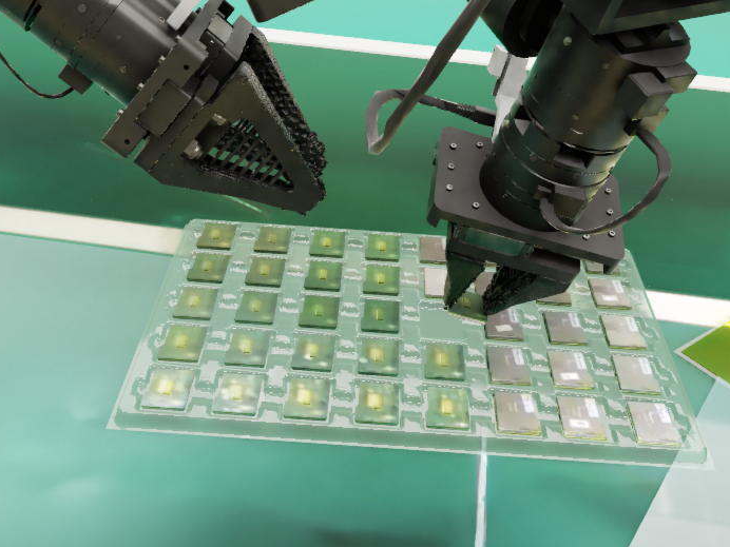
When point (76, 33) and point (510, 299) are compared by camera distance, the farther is point (510, 299).
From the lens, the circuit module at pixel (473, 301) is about 0.511 metres away.
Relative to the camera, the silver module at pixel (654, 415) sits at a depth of 0.475 metres.
